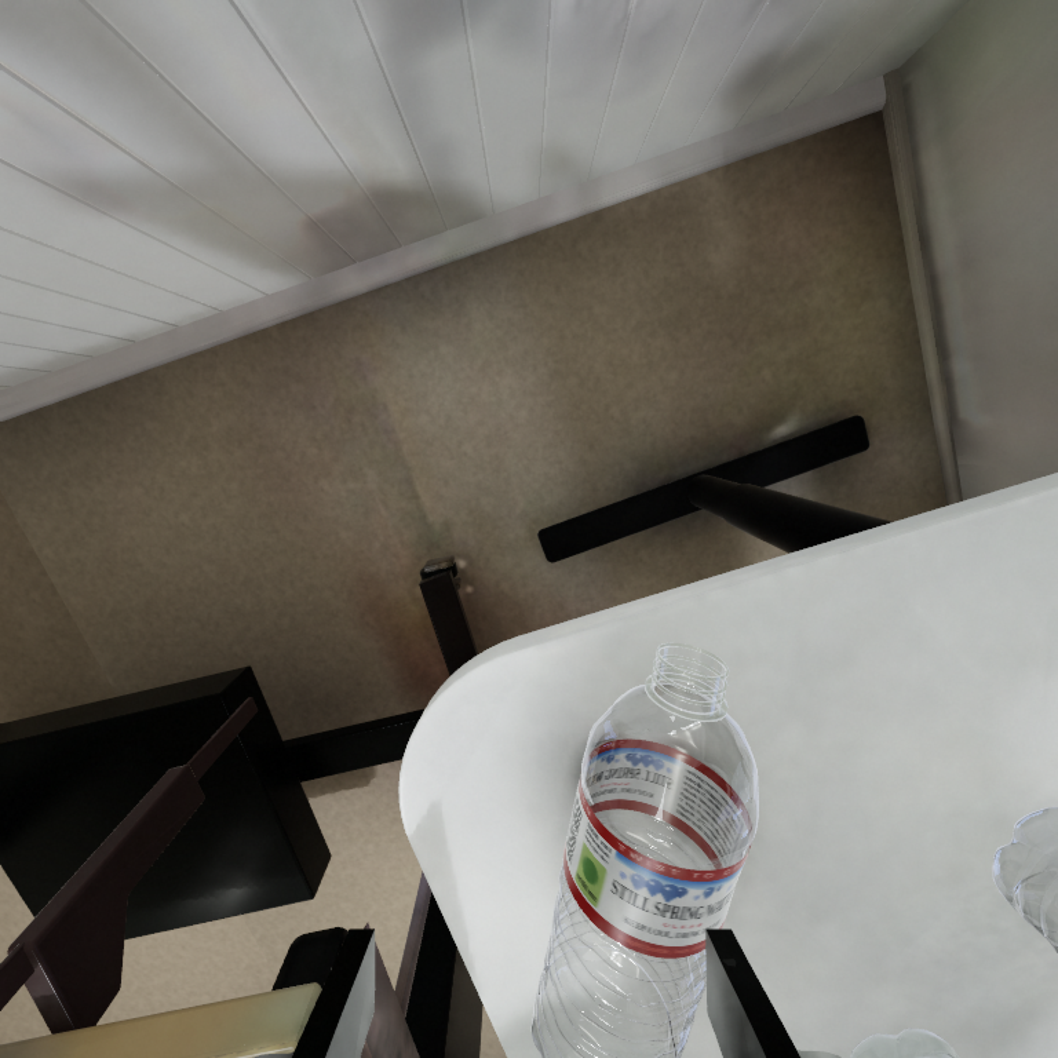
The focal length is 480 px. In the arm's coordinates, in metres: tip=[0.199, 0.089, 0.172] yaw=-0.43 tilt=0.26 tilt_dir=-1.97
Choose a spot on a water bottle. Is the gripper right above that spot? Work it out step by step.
Water bottle: at (633, 941)
Going straight down, the gripper lands at: (534, 743)
Error right in the picture ≈ 0.033 m
Error up in the picture ≈ -0.032 m
Picture right, in the arm's axes = (cos(yaw), sin(yaw)) = (cos(-0.43), sin(-0.43)) = (0.909, -0.417)
Picture up, in the arm's axes = (-sin(yaw), cos(yaw)) = (0.417, 0.909)
Move = error right × picture right + error up × picture up = 0.033 × (0.909, -0.417) + (-0.032) × (0.417, 0.909) = (0.017, -0.043) m
Goal = tip + move = (0.199, 0.089) + (0.017, -0.043) = (0.216, 0.046) m
Distance to move = √(0.017² + (-0.043)²) = 0.046 m
Lined up (within 0.02 m)? 0.046 ≥ 0.02, so no
